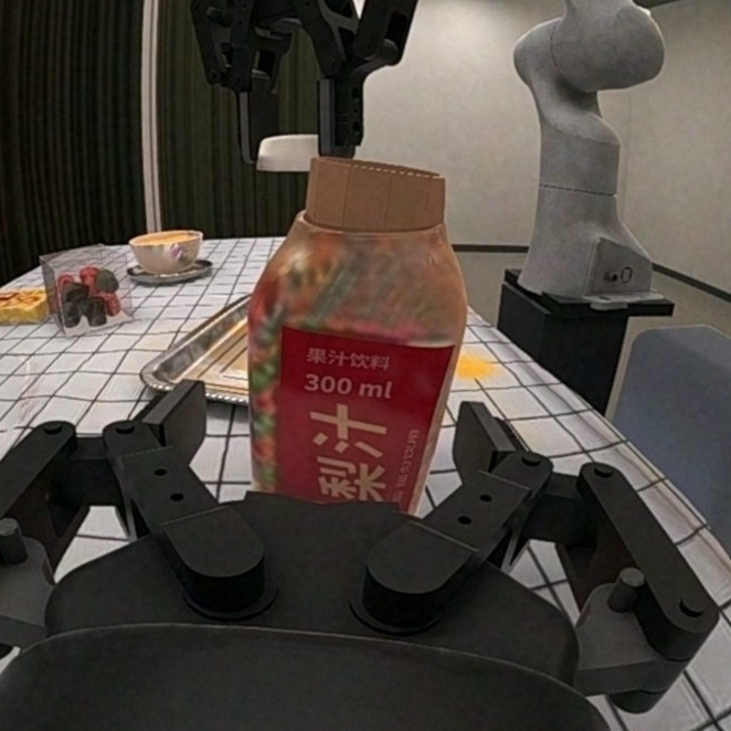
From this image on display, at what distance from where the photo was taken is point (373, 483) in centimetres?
13.5

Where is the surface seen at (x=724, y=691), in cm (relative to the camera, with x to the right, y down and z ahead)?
(14.6, 13.6, 11.6)

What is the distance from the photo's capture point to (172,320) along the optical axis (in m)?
0.484

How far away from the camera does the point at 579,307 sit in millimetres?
532

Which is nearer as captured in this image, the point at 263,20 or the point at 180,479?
the point at 180,479

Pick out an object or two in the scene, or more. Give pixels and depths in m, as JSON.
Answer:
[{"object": "clear plastic box", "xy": [92, 300], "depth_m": 0.436}, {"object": "bowl", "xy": [147, 258], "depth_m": 0.615}, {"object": "bottle", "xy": [374, 284], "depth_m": 0.105}]

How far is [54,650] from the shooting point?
0.087 feet

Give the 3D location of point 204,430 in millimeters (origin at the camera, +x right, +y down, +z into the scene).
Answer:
(-54, 22, 149)

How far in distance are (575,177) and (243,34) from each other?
461 millimetres

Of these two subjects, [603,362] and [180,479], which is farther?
[603,362]

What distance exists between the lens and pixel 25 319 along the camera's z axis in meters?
0.461

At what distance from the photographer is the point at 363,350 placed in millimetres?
113

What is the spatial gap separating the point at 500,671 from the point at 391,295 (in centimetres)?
8.7

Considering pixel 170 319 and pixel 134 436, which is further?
pixel 170 319

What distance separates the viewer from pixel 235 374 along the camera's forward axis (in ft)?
1.202

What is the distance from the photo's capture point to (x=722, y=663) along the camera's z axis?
129 mm

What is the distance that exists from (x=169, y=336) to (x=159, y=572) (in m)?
0.415

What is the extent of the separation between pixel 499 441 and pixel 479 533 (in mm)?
51
